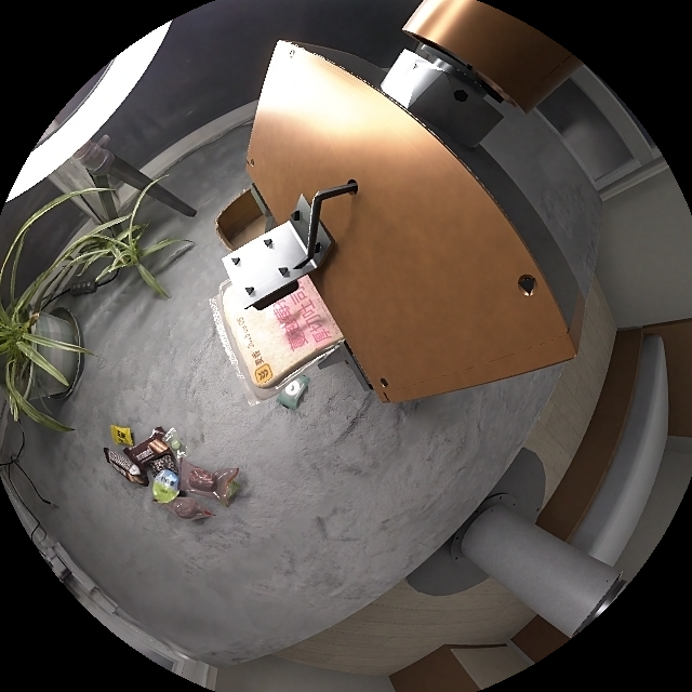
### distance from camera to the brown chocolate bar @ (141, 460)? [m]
0.253m.

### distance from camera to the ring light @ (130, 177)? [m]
0.173m.

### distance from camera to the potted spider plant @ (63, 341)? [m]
0.212m.

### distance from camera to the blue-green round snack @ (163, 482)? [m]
0.253m.

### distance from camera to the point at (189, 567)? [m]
0.260m.

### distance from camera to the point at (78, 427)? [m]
0.242m.

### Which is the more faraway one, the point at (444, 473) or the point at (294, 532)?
The point at (444, 473).

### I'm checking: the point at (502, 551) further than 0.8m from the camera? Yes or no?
No.

